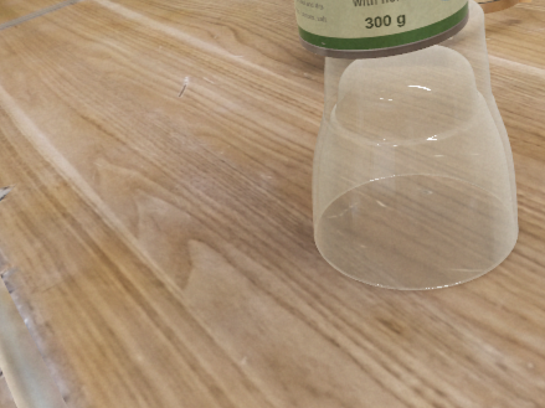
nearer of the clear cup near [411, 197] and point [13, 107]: the clear cup near [411, 197]
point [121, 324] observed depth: 30.2 cm
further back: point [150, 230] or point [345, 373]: point [150, 230]
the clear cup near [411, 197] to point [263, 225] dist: 9.9 cm
